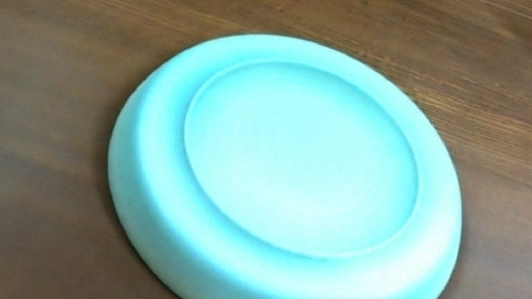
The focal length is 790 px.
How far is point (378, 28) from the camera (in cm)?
51.6
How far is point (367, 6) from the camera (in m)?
0.53
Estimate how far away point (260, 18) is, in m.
0.48
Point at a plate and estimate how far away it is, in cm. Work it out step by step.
Position in the image: (324, 178)
Opposite edges: (122, 108), (451, 273)
Size in pixels = √((451 - 122)² + (273 - 108)²) = 368 px
Actual size ≈ 17.3 cm
Depth = focal length × actual size / size in pixels = 790 × 17.3 / 368 = 37.1 cm
